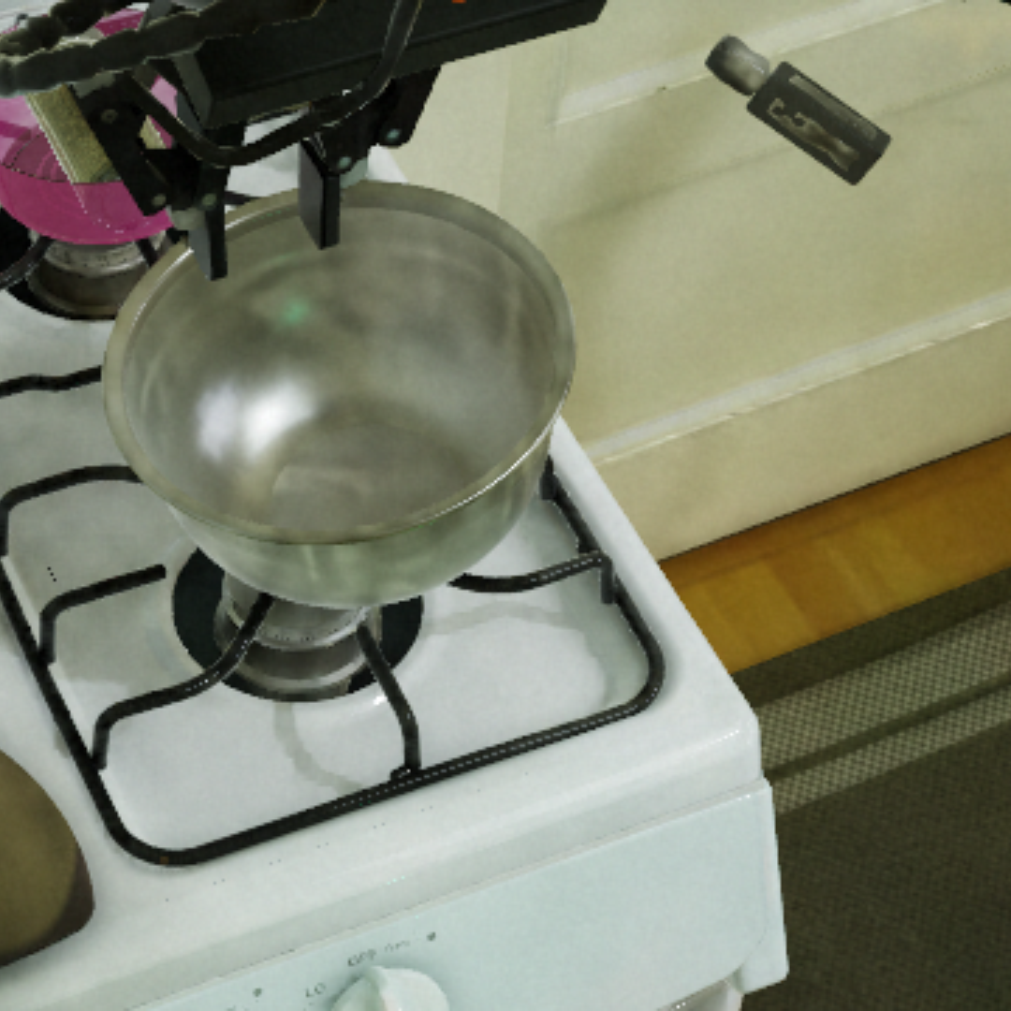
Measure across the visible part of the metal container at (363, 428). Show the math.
Real span: about 17.3 cm
Edge pixels: (191, 538), (508, 222)
Span in the image = sqrt((508 - 191)^2 + (538 - 222)^2) = 448 px
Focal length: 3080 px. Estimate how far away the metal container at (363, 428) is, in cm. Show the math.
Depth = focal length * real span / span in the image = 3080 * 17.3 / 448 = 118.9 cm
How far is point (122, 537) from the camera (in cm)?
127.1
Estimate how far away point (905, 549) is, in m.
2.455
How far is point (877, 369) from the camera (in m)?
2.382
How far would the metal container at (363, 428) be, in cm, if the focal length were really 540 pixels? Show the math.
Depth = focal length * real span / span in the image = 540 * 17.3 / 448 = 20.9 cm
